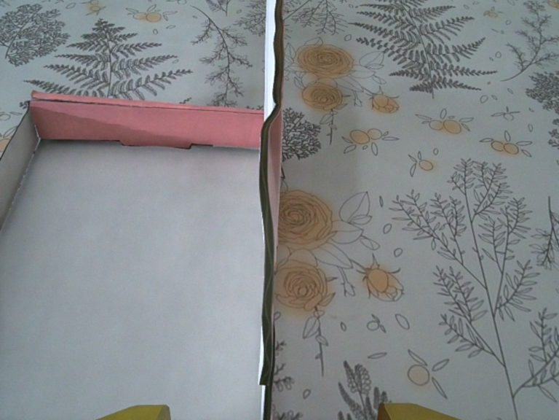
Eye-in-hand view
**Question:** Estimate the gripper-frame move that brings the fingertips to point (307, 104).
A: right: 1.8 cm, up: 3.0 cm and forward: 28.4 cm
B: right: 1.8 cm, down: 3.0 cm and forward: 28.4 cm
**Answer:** B: right: 1.8 cm, down: 3.0 cm and forward: 28.4 cm

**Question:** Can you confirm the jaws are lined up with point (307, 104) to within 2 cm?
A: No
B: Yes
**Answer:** A: No

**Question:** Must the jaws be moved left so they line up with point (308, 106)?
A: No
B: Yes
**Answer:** A: No

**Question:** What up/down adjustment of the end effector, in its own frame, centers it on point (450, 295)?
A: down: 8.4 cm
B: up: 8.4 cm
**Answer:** A: down: 8.4 cm

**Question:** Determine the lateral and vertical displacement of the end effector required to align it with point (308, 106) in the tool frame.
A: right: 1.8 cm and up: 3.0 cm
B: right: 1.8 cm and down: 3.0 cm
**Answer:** B: right: 1.8 cm and down: 3.0 cm

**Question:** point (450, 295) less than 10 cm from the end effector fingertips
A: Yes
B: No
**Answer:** B: No

